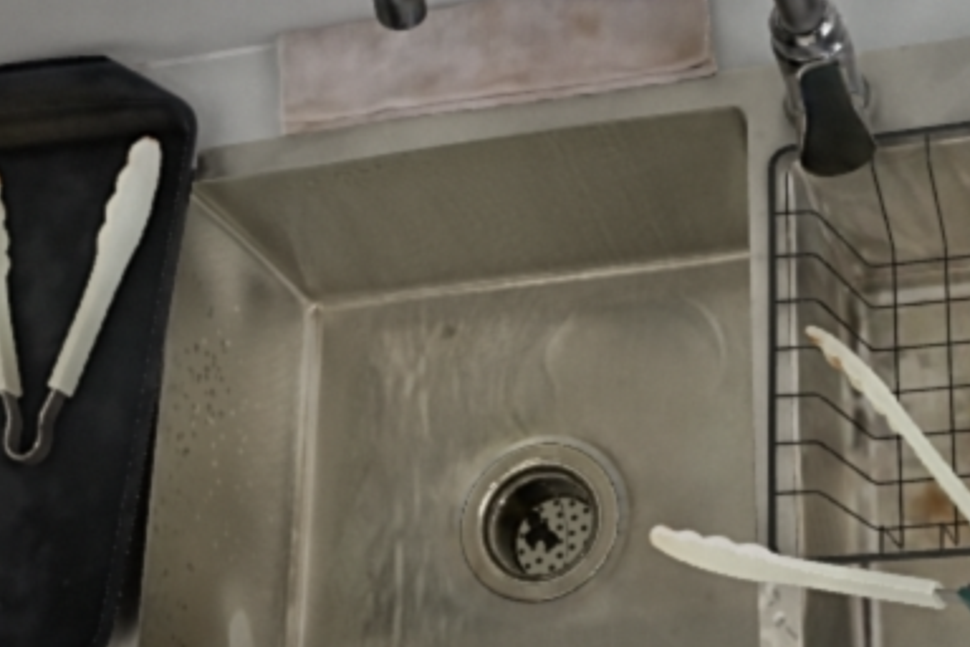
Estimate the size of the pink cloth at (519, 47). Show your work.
Actual size: about 27.7 cm
Edges: (280, 83), (709, 20)
Apparent size = sqrt((709 - 280)^2 + (83 - 20)^2) = 434 px
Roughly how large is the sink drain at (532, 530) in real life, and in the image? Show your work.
Actual size: about 11.2 cm
Edges: (480, 583), (598, 465)
Apparent size = sqrt((598 - 480)^2 + (583 - 465)^2) = 167 px
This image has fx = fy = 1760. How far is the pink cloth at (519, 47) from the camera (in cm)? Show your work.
Depth = focal length * actual size / apparent size = 1760 * 27.7 / 434 = 112.3 cm
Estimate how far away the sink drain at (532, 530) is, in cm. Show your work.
Depth = focal length * actual size / apparent size = 1760 * 11.2 / 167 = 118.0 cm
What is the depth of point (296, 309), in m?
1.250
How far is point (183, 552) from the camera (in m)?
1.076
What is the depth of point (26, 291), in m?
1.112
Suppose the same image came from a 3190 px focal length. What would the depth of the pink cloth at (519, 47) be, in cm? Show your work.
Depth = focal length * actual size / apparent size = 3190 * 27.7 / 434 = 203.6 cm
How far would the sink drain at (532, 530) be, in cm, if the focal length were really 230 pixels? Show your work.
Depth = focal length * actual size / apparent size = 230 * 11.2 / 167 = 15.4 cm
